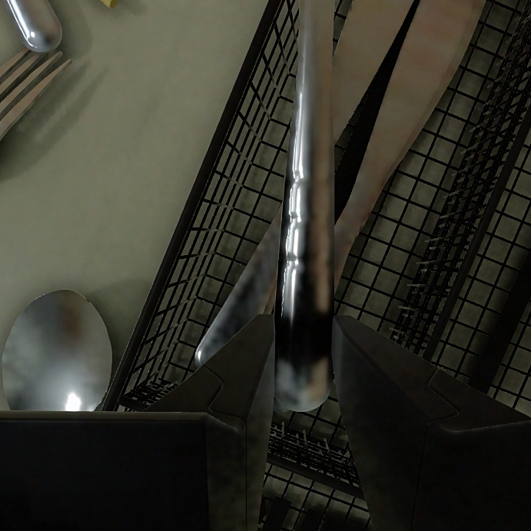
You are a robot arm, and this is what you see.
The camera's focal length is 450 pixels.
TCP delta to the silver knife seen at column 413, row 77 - right by 0.05 meters, up by 0.06 meters, forward by 0.09 meters
